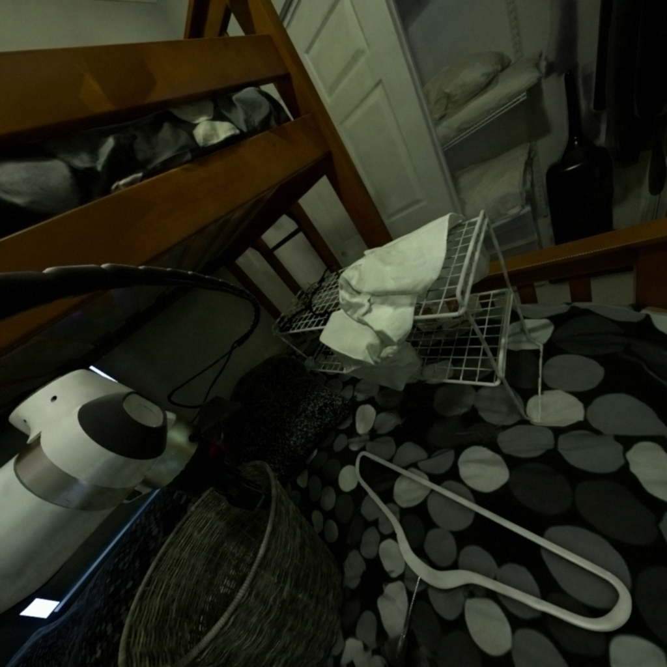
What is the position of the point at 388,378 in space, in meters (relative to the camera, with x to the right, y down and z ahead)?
(0.120, 0.097, 0.484)

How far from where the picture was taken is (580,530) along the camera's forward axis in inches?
12.76

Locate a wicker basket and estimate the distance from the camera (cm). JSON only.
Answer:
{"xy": [246, 622], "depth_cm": 29.0}

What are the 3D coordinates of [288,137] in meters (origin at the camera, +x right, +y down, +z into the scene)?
(-0.104, -0.456, 0.516)

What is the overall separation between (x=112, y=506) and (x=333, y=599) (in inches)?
17.31

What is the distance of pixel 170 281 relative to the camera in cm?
14.5

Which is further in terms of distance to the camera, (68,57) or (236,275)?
(236,275)

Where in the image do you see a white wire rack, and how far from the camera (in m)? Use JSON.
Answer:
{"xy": [507, 307], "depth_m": 0.453}

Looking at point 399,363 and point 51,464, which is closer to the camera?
point 51,464

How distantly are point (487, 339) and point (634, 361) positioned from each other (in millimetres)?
241

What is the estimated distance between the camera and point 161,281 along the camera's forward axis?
136mm

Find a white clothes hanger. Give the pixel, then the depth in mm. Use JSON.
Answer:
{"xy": [435, 579], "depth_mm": 358}

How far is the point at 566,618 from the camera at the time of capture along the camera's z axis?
27.4 cm

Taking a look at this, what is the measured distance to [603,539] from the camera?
0.31 metres

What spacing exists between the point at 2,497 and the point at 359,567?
21.14 inches

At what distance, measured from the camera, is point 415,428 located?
56.9 cm

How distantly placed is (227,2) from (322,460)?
3.728 feet

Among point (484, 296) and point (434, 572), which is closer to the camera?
point (434, 572)

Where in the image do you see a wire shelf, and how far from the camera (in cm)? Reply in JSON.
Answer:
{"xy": [468, 314], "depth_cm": 30.8}

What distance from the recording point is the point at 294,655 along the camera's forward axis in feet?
1.13

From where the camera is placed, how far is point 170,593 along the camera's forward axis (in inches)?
15.41
